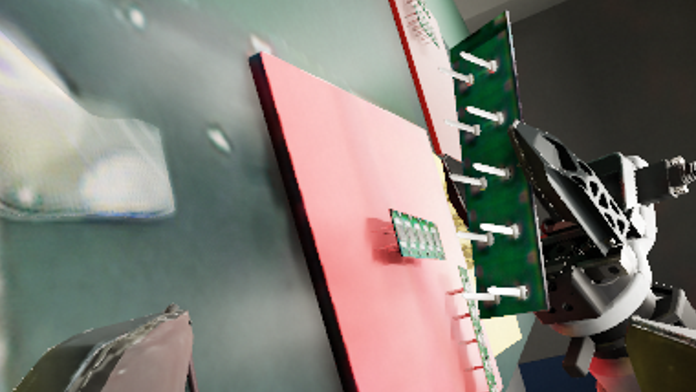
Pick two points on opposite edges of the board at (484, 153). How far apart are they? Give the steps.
Actual span ~ 15.3 cm
Opposite edges: (468, 36), (507, 314)
Span in the image = sqrt((507 - 468)**2 + (314 - 36)**2) = 281 px
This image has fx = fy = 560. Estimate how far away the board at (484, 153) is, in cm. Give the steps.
Depth = focal length * actual span / span in the image = 560 * 15.3 / 281 = 30.5 cm
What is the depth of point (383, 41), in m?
0.803
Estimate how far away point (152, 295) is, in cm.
23.4
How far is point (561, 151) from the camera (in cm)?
26.9
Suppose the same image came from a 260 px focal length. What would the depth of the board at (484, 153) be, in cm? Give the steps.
Depth = focal length * actual span / span in the image = 260 * 15.3 / 281 = 14.2 cm
